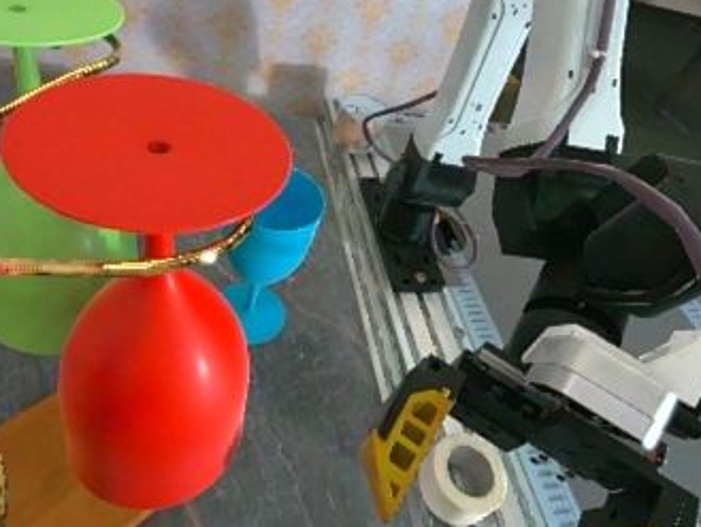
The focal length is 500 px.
Which object, the point at [361, 41] or the green wine glass at pixel [50, 5], has more distance to the camera?
Answer: Between the point at [361, 41] and the green wine glass at pixel [50, 5], the object deeper in the scene is the point at [361, 41].
Can you tell me which is farther away, the point at [393, 359] or the red wine glass at pixel [131, 126]?
Answer: Measured from the camera, the farther of the point at [393, 359] and the red wine glass at pixel [131, 126] is the point at [393, 359].
Could you work out the distance between the point at [105, 446] and the red wine glass at pixel [131, 126] in mm?
Answer: The segment joining the point at [105, 446] and the red wine glass at pixel [131, 126] has a length of 121 millimeters.
What depth would a depth sensor at the camera report for the point at [111, 173] in mm?
Answer: The depth of the point at [111, 173] is 124 millimeters.
Not the pixel distance, the real one: how far is the green wine glass at pixel [50, 5] from the point at [43, 265] in mm?
Answer: The actual distance between the green wine glass at pixel [50, 5] and the point at [43, 265] is close to 135 millimeters.
Figure out whether the point at [43, 265] or the point at [565, 193] is nearer the camera.
Answer: Of the two, the point at [565, 193] and the point at [43, 265], the one nearest the camera is the point at [43, 265].
From where this photo was taken, how far away is the point at [693, 254] in mm?
Answer: From where the picture was taken, the point at [693, 254] is about 211 millimeters away.
Determine the distance from the point at [361, 41] to the point at [111, 173]. Measure in mm.
Answer: Taking depth into account, the point at [361, 41] and the point at [111, 173] are 752 millimeters apart.
